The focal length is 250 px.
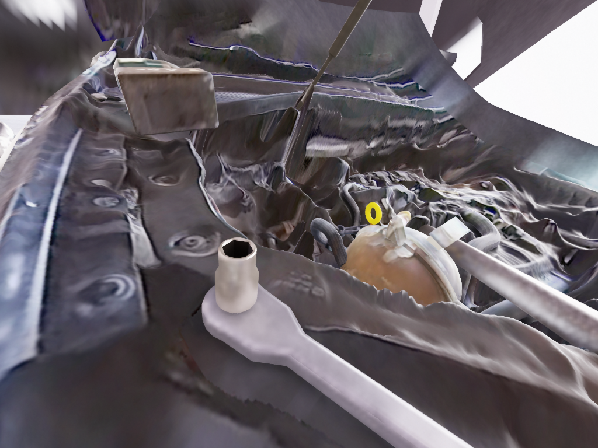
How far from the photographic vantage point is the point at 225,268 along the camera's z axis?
11.5 cm

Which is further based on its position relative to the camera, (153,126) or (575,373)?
(153,126)

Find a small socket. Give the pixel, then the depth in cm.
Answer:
[242,286], 11.9 cm

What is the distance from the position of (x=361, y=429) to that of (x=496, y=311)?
0.303 metres

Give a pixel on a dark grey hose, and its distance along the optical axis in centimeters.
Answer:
(332, 242), 33.7 centimeters

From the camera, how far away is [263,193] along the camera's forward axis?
0.549 metres

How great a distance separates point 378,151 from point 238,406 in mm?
892

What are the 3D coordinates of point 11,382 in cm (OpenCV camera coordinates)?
(-10.9, 6.0, 9.4)

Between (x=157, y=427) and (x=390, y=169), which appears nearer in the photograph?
(x=157, y=427)

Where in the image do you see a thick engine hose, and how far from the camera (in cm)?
(486, 230), 47.1 cm

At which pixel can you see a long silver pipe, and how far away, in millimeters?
(566, 310), 201 millimeters

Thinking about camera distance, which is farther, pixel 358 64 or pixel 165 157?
pixel 358 64

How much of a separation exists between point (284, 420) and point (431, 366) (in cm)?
8.3

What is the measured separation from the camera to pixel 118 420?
0.339 ft

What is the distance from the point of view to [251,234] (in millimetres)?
498

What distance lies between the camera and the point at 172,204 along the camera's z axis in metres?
0.219

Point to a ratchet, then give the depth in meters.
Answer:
[268,335], 0.122 meters

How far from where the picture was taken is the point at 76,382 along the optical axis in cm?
10.5

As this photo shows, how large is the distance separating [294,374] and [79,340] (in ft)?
0.335

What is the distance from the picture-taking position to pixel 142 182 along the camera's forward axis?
0.239 metres

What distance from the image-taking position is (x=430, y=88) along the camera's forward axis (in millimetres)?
758

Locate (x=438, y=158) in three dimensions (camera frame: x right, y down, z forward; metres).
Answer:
(0.471, -0.219, 0.832)
